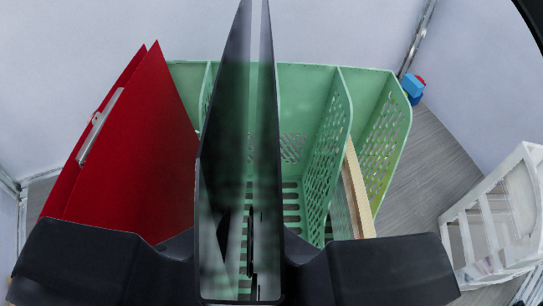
How far is the fingertip position from the green file organizer rack at (x=304, y=87) in m? Round it.
About 0.24 m.
Left of the end effector or right of it, where's the spot at pixel (x=335, y=137)?
Should be right.
what sideways move puts the gripper in line with the spot at pixel (x=74, y=44) in m? Round it.
Probably 0.30 m to the left.
how far do the fingers have to go forward to get to the spot at pixel (x=74, y=44)
Use m. Round it.
Approximately 0.29 m.
